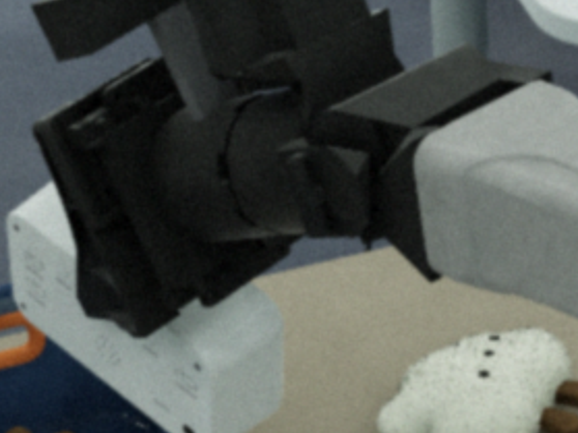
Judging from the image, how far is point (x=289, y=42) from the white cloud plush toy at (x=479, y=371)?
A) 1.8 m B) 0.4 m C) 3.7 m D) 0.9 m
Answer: B)
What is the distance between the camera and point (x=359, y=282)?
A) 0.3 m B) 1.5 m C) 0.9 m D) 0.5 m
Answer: B)
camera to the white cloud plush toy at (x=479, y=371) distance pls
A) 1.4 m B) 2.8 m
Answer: A)
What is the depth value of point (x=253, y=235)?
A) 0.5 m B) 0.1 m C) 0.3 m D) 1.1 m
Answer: D)
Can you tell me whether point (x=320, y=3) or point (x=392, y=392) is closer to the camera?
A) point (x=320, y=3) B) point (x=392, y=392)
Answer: A)
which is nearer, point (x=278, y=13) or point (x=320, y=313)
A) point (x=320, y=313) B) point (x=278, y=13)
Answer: B)
